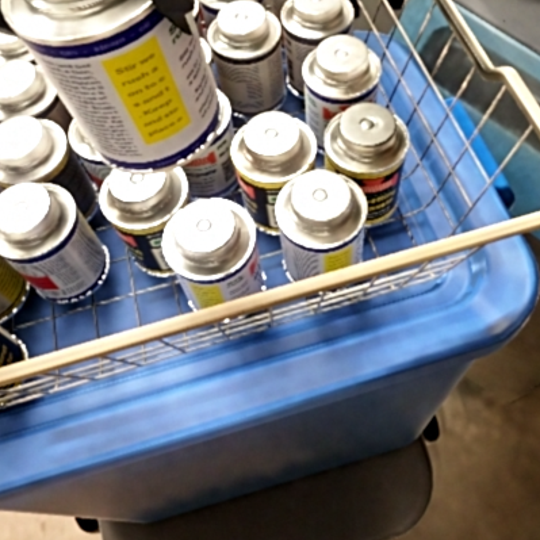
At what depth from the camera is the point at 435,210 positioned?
52.0cm

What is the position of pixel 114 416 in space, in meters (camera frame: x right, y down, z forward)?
(-0.118, 0.111, 0.451)

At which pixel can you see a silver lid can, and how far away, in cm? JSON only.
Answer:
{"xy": [35, 229], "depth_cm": 41.8}

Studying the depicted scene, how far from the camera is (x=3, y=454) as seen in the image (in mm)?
446

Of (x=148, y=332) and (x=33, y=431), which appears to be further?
(x=33, y=431)

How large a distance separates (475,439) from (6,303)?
1.033 meters

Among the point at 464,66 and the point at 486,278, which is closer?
the point at 486,278

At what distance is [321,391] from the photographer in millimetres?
443

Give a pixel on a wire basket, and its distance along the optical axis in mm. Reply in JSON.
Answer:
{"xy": [0, 378], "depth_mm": 313}

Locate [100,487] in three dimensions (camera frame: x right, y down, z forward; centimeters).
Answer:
(-15.6, 20.0, 55.2)

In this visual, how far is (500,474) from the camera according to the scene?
1.193m

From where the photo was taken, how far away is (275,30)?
0.515 meters

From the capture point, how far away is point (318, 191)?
407 mm

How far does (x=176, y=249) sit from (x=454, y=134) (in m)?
0.291

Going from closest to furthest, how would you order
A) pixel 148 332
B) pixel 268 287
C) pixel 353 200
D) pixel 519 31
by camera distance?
1. pixel 148 332
2. pixel 353 200
3. pixel 268 287
4. pixel 519 31

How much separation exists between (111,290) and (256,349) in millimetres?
148

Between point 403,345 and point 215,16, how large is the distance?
0.354 meters

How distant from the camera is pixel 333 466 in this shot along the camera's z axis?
796mm

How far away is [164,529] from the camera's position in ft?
2.627
